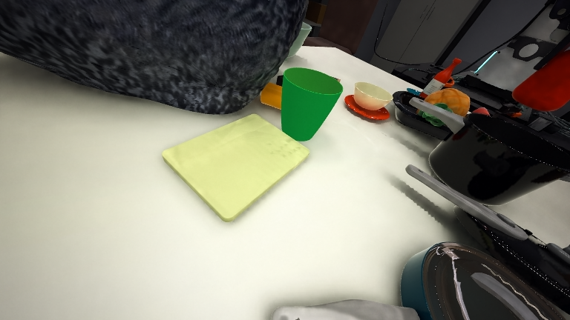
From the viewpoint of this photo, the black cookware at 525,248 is 155 millimeters away.
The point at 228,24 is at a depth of 187 millimeters.
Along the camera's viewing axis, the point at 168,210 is 154 millimeters out.
